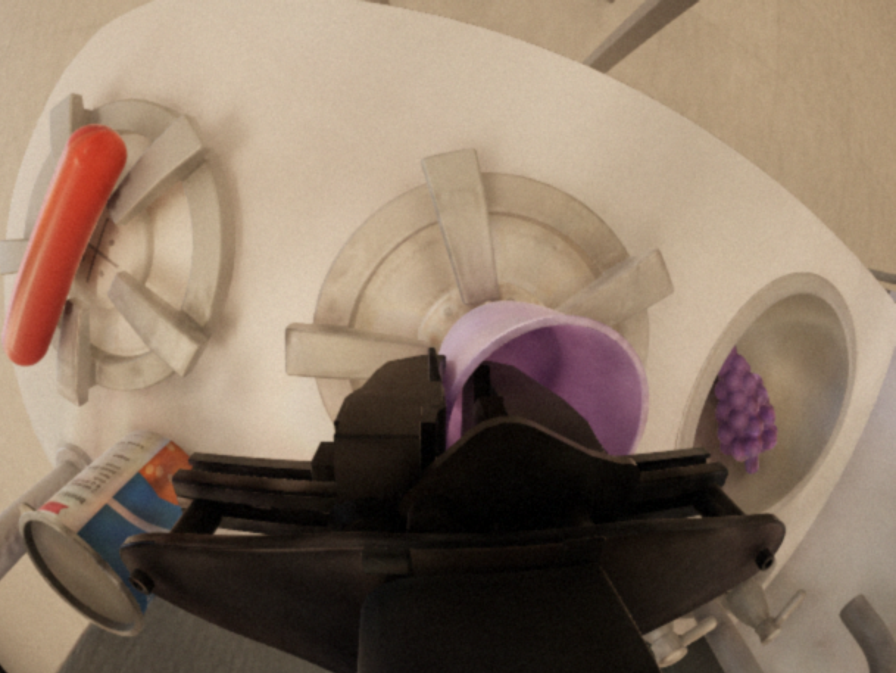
How far apart are the fingertips and the toy hot dog located at 37,302 (millimetres)? around 160 millimeters
How far apart are the fingertips and the tap handle located at 754,614 (millimetres)? around 262 millimeters
How far apart are the fingertips and the purple toy grapes located at 740,439 (millimetres)? around 210 millimeters
